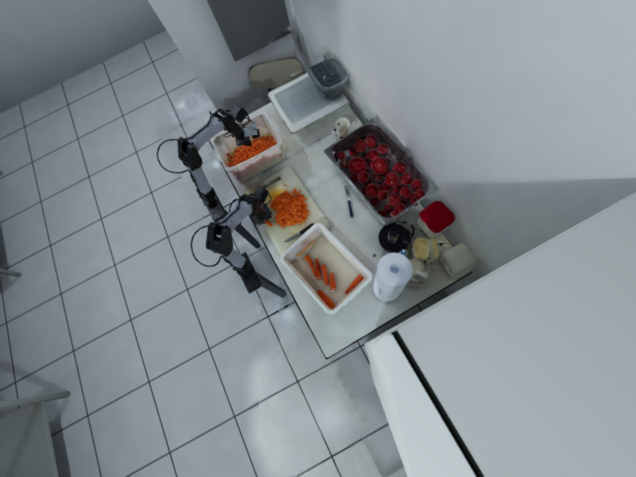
Q: distance between the deep white tub @ (252, 169) and the freezer door @ (421, 434)? ~1.55m.
Is the camera more than 4m away from the deep white tub @ (252, 169)? (Y/N) N.
What's the range from the camera to the freezer door @ (421, 434)? ~0.57m.
What's the as-the-crow-flies distance from the white carrot bin @ (334, 252) to the surface at (528, 219)? ~0.86m.
How far from the camera would you say the surface at (285, 230) is? ~1.73m.
What's farther from the viewpoint: the white carrot bin @ (334, 252) or the surface at (528, 219)? The white carrot bin @ (334, 252).
